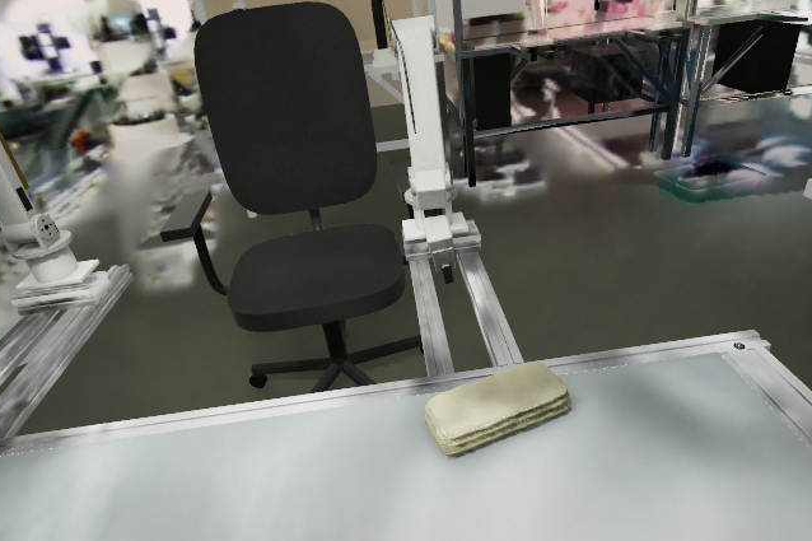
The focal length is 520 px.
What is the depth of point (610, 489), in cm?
43.6
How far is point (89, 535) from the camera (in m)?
0.454
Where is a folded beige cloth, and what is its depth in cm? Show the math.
Pixel: (517, 402)
Endpoints: (430, 431), (561, 380)
Span in pixels = √((561 - 430)² + (431 - 380)²) = 141 px
Physical span ≈ 13.8 cm
Depth = focal length · physical span / span in pixels = 520 · 13.8 / 141 = 50.9 cm
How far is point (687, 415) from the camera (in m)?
0.494
